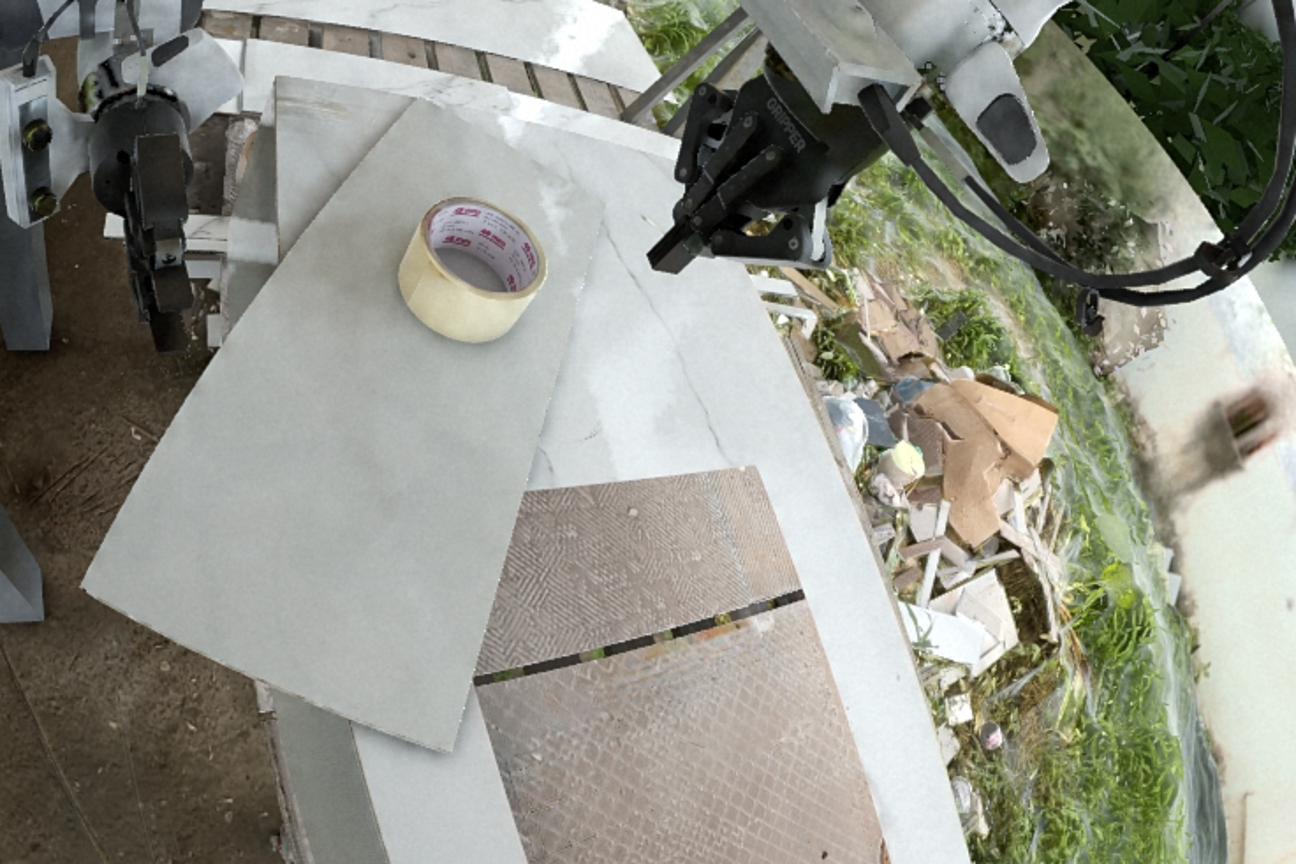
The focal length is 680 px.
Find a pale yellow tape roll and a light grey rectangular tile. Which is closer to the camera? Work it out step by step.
Pale yellow tape roll: pixel (442, 294), depth ≈ 41.2 cm
Light grey rectangular tile: pixel (365, 576), depth ≈ 33.5 cm
Compare the depths: 33.5 < 41.2
Closer: light grey rectangular tile
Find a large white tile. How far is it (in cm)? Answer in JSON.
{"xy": [516, 18], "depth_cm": 137.4}
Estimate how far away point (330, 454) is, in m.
0.358
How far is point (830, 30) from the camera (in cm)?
17.8
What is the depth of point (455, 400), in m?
0.420
